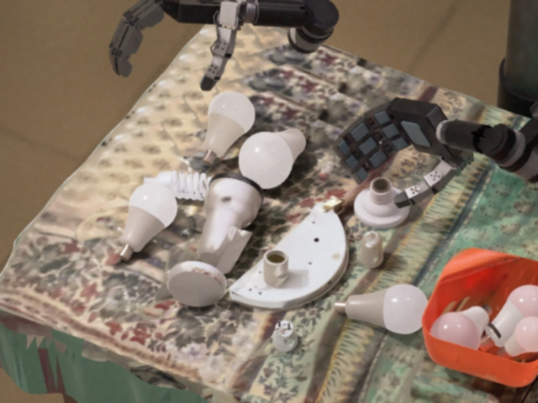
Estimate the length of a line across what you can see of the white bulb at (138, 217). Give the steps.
Actual span ≈ 7.2 cm
Edges: (128, 205), (154, 235)
Span in the image = √((154 − 128)² + (235 − 205)²) = 40 px
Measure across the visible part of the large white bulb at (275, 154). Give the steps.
Actual span ≈ 9.3 cm
Edges: (248, 138), (292, 164)
Span in the image = √((292 − 248)² + (164 − 138)²) = 51 px
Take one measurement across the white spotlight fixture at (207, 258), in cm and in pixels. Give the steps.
Actual span ≈ 25.9 cm
Edges: (187, 305), (244, 176)
Span in the image = √((244 − 187)² + (305 − 176)²) = 141 px
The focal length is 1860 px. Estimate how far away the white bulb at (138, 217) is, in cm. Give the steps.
Distance = focal length × actual span / span in the image = 1860 × 7.2 / 40 = 334.8 cm
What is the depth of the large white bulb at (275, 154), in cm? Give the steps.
Distance = focal length × actual span / span in the image = 1860 × 9.3 / 51 = 339.2 cm
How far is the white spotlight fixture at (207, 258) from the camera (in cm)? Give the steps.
Distance = focal length × actual span / span in the image = 1860 × 25.9 / 141 = 341.7 cm
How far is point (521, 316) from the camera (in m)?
3.12
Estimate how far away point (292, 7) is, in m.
3.34
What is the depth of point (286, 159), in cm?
338.2
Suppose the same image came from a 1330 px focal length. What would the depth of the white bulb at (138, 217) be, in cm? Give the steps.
Distance = focal length × actual span / span in the image = 1330 × 7.2 / 40 = 239.4 cm
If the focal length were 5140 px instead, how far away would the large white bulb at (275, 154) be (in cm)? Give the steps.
Distance = focal length × actual span / span in the image = 5140 × 9.3 / 51 = 937.3 cm
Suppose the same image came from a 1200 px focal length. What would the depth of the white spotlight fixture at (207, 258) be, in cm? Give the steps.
Distance = focal length × actual span / span in the image = 1200 × 25.9 / 141 = 220.4 cm
